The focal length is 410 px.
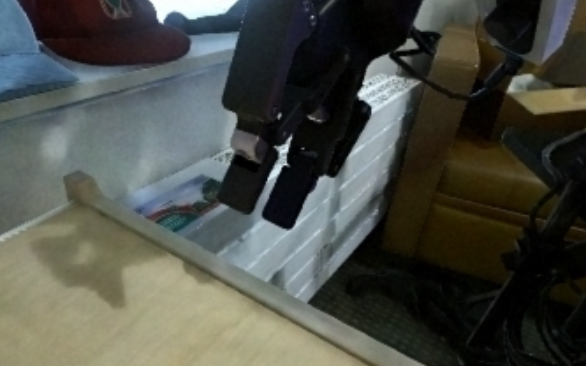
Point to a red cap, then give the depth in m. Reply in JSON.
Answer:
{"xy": [67, 11], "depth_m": 0.465}

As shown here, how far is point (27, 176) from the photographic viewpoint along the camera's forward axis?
1.347ft

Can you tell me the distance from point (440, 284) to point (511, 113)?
0.550 metres

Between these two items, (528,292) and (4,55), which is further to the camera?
(528,292)

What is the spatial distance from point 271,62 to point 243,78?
1.6 centimetres

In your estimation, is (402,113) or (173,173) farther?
(402,113)

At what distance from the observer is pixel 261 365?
247 millimetres

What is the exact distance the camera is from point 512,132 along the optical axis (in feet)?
1.686

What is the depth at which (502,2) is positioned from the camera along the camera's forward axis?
0.784 ft

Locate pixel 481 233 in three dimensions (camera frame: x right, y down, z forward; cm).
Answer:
(51.4, 14.1, 121.3)

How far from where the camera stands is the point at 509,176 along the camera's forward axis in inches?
44.44

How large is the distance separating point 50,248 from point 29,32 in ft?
0.861

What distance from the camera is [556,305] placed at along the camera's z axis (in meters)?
1.383

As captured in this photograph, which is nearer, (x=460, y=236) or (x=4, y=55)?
(x=4, y=55)

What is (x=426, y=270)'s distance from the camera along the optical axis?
1.392 m

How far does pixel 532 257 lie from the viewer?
0.411 meters

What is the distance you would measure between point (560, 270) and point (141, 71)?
1.603ft

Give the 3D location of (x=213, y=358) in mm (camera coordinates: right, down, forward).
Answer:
(-50, 108, 246)
